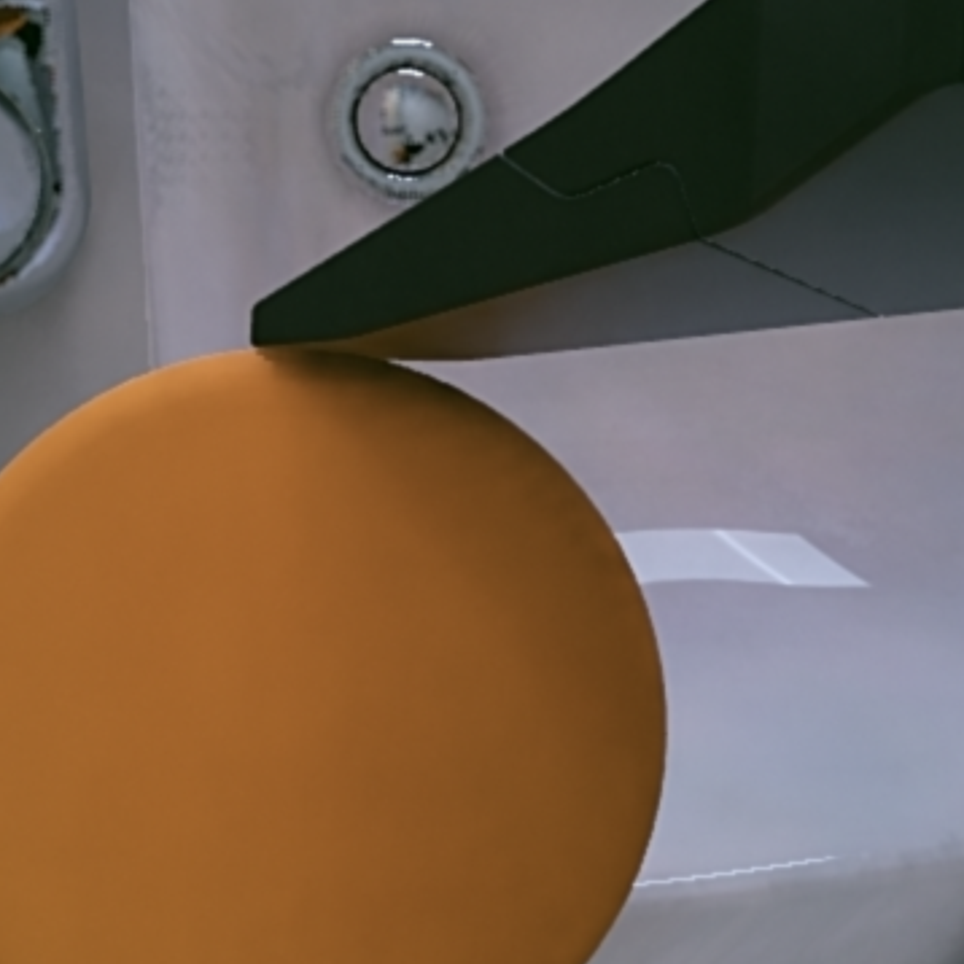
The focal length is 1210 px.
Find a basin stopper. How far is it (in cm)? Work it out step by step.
Position in the image: (405, 100)
Edge pixels: (371, 86), (441, 156)
Apparent span = sqrt((441 - 371)^2 + (156 - 86)^2) = 99 px
Physical span: about 3.2 cm
Distance = focal length * physical span / apparent span = 1210 * 3.2 / 99 = 39.1 cm
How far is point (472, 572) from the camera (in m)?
0.112
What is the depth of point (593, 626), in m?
0.113
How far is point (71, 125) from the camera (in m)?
0.236
